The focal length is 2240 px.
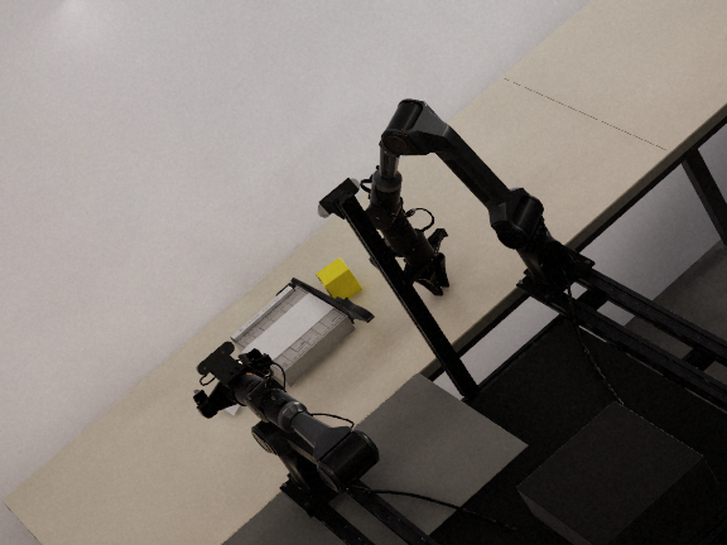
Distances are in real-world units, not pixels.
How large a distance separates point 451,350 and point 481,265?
388mm

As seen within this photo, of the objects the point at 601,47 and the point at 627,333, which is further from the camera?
the point at 601,47

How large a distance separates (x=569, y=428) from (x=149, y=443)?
1.01 meters

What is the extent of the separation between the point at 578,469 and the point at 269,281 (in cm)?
123.8

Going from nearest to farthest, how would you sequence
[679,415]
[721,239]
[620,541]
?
[620,541] < [679,415] < [721,239]

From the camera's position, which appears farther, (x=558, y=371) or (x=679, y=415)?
(x=558, y=371)

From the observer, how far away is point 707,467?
361.6 centimetres

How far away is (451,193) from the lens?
469.7cm

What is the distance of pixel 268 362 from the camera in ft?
13.22

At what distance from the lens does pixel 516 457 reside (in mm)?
3949

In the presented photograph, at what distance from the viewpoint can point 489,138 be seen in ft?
15.71

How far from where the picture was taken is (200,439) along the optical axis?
447.5cm

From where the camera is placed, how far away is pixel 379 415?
166.88 inches

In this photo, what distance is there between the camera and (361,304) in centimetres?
455.1

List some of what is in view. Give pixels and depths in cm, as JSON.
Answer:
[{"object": "yellow cube", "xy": [338, 285], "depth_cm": 456.4}, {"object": "grey paper cutter", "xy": [309, 348], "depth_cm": 444.8}, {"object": "white paper", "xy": [288, 322], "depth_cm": 455.6}]

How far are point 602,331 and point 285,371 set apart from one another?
2.313 feet

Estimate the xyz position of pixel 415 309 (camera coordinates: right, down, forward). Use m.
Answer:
(0.094, 0.067, 4.032)

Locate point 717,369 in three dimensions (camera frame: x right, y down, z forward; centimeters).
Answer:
(80.1, 21.9, 505.5)
